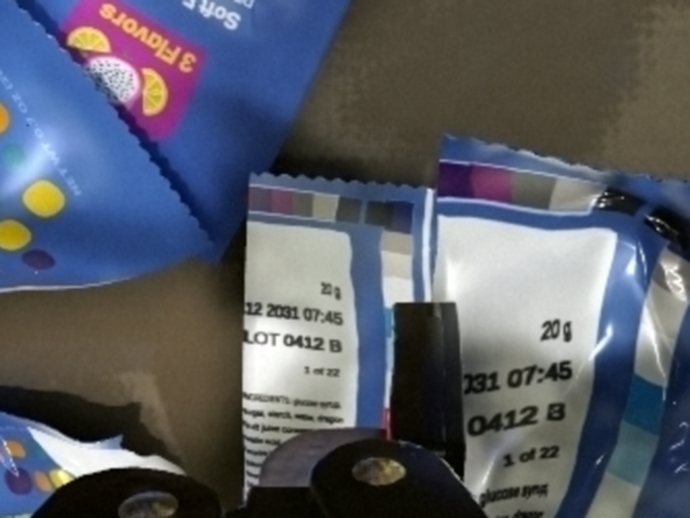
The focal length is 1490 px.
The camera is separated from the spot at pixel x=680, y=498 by 16.9cm.
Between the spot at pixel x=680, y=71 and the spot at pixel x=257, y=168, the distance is 7.9cm.
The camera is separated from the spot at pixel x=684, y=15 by 26.3cm.
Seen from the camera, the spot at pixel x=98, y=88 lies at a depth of 26.1cm.
